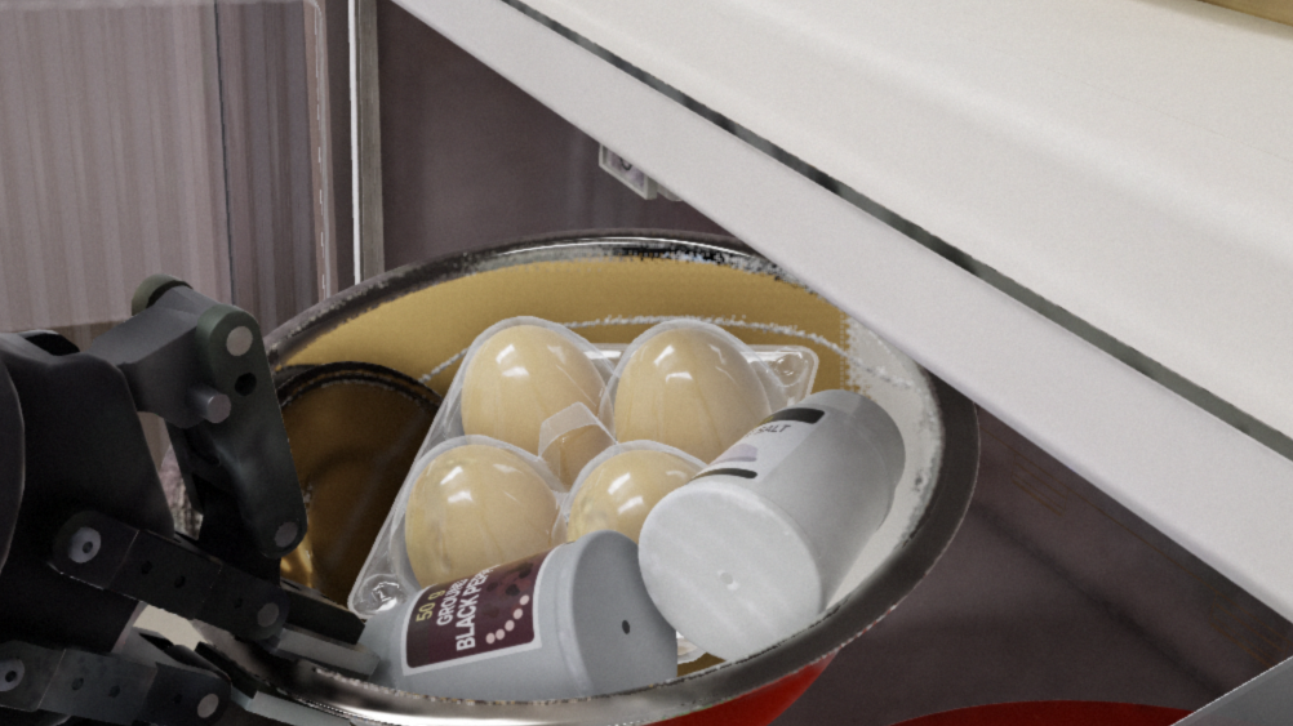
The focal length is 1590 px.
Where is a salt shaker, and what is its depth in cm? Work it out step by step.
Pixel: (742, 530)
Edge pixels: (725, 451), (836, 591)
Apparent span = sqrt((836 - 725)**2 + (591 - 451)**2) = 179 px
True span ~ 4.0 cm
Distance from the camera = focal length * true span / apparent span = 1590 * 4.0 / 179 = 35.5 cm
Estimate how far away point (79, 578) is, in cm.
27.8
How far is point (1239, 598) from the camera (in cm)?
56.2
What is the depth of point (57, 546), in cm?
27.1
